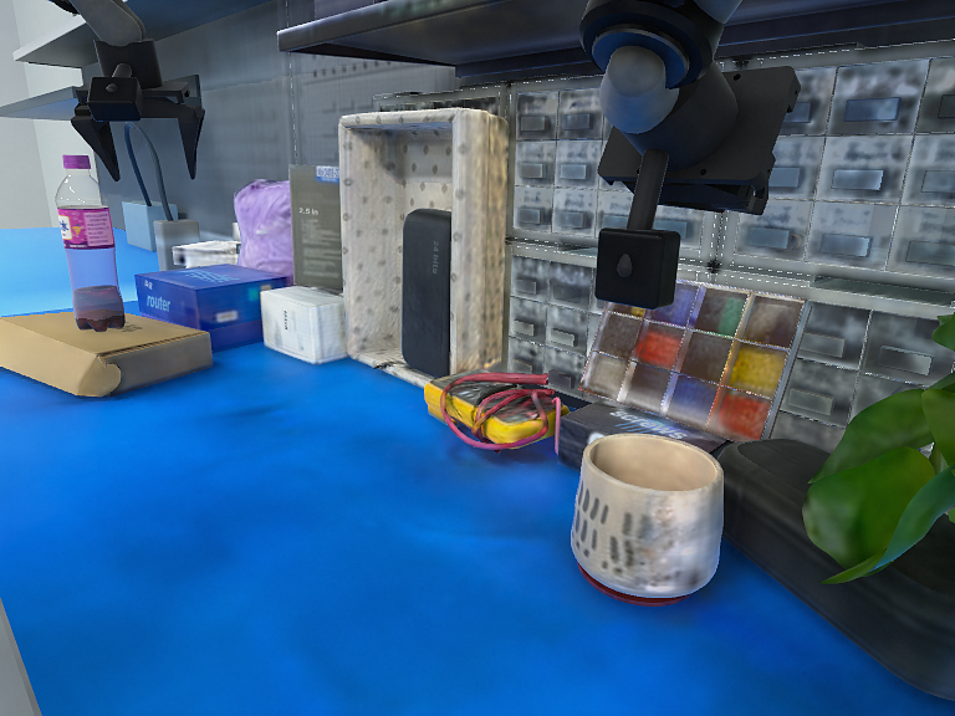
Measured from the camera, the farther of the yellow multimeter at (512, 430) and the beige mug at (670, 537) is the yellow multimeter.
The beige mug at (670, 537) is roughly 10cm across.
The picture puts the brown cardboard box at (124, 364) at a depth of 78cm.
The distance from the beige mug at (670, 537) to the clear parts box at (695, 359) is 23cm.
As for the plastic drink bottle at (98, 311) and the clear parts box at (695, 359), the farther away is the plastic drink bottle.
